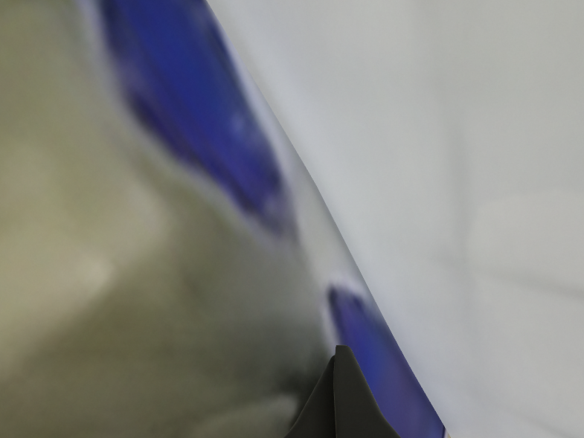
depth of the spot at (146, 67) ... 3.7 inches.
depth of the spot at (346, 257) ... 5.1 inches.
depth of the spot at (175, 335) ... 3.5 inches.
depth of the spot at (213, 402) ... 3.6 inches.
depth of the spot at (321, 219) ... 5.0 inches.
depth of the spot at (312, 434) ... 2.9 inches.
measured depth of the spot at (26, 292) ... 2.9 inches.
